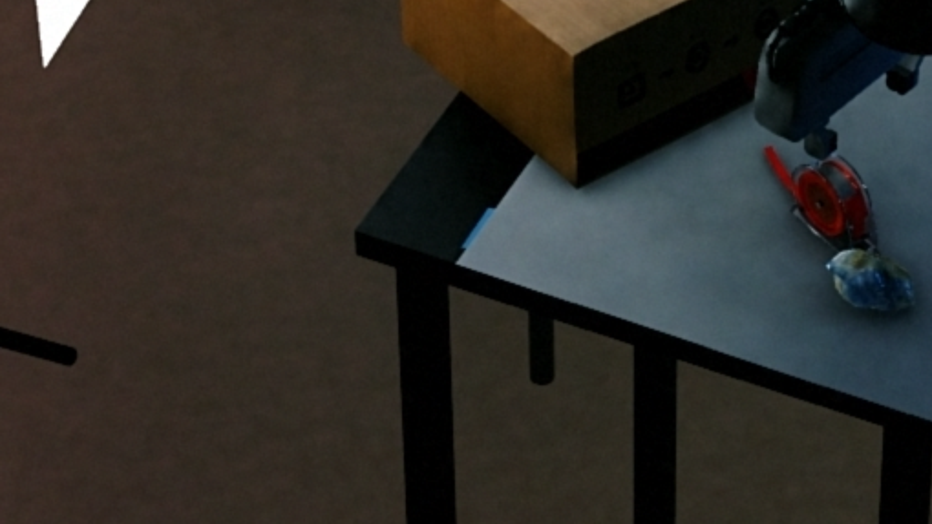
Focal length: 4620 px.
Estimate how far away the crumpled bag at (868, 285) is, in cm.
325.1
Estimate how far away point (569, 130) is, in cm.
336.9
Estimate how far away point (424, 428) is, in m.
3.50
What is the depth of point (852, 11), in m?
2.95
